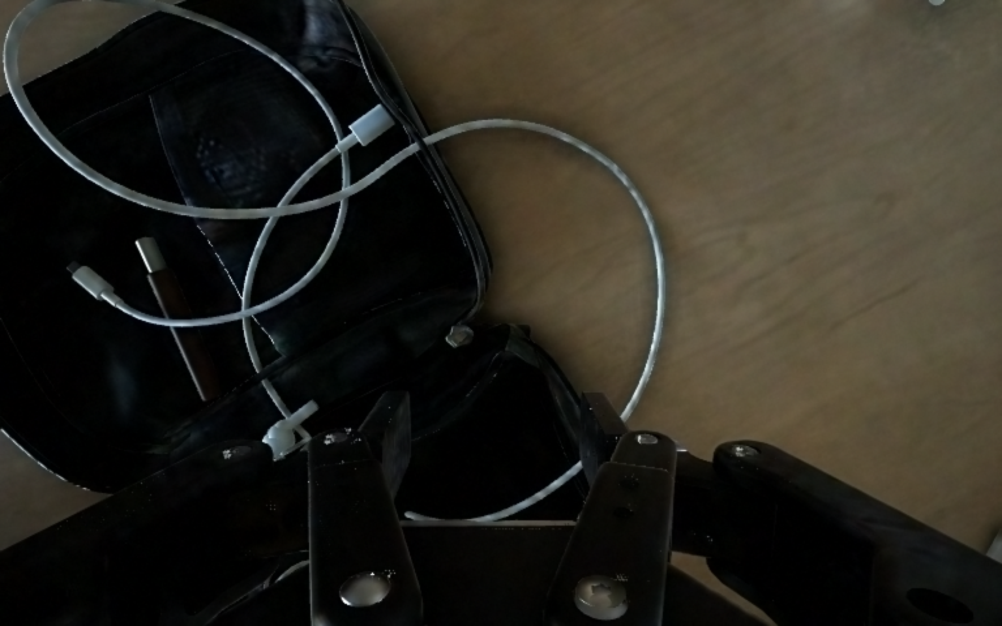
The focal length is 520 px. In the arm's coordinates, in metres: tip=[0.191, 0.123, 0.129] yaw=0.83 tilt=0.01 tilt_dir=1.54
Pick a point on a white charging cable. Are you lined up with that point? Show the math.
White charging cable: pixel (376, 116)
Where the gripper would land: (495, 364)
Offset right in the image ≈ -0.048 m
Offset up in the image ≈ 0.103 m
Image right, in the arm's axes = (cos(yaw), sin(yaw)) = (cos(0.83), sin(0.83)) = (0.675, 0.738)
Image up, in the arm's axes = (-sin(yaw), cos(yaw)) = (-0.738, 0.675)
Move = offset right × image right + offset up × image up = -0.048 × (0.675, 0.738) + 0.103 × (-0.738, 0.675) = (-0.108, 0.034) m
Goal = tip + move = (0.191, 0.123) + (-0.108, 0.034) = (0.083, 0.157) m
Distance to move = √((-0.108)² + 0.034²) = 0.113 m
Lined up (within 0.02 m)? 0.113 ≥ 0.02, so no
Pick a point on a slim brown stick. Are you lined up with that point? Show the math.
Slim brown stick: pixel (148, 249)
Where the gripper would land: (495, 364)
Offset right in the image ≈ -0.150 m
Offset up in the image ≈ 0.048 m
Image right, in the arm's axes = (cos(yaw), sin(yaw)) = (cos(0.83), sin(0.83)) = (0.675, 0.738)
Image up, in the arm's axes = (-sin(yaw), cos(yaw)) = (-0.738, 0.675)
Move = offset right × image right + offset up × image up = -0.150 × (0.675, 0.738) + 0.048 × (-0.738, 0.675) = (-0.137, -0.078) m
Goal = tip + move = (0.191, 0.123) + (-0.137, -0.078) = (0.054, 0.045) m
Distance to move = √((-0.137)² + (-0.078)²) = 0.158 m
Lined up (within 0.02 m)? 0.158 ≥ 0.02, so no
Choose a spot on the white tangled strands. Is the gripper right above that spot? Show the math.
White tangled strands: pixel (281, 447)
Where the gripper would land: (495, 364)
Offset right in the image ≈ -0.096 m
Offset up in the image ≈ -0.039 m
Image right, in the arm's axes = (cos(yaw), sin(yaw)) = (cos(0.83), sin(0.83)) = (0.675, 0.738)
Image up, in the arm's axes = (-sin(yaw), cos(yaw)) = (-0.738, 0.675)
Move = offset right × image right + offset up × image up = -0.096 × (0.675, 0.738) + (-0.039) × (-0.738, 0.675) = (-0.036, -0.097) m
Goal = tip + move = (0.191, 0.123) + (-0.036, -0.097) = (0.155, 0.026) m
Distance to move = √((-0.036)² + (-0.097)²) = 0.103 m
Lined up (within 0.02 m)? 0.103 ≥ 0.02, so no
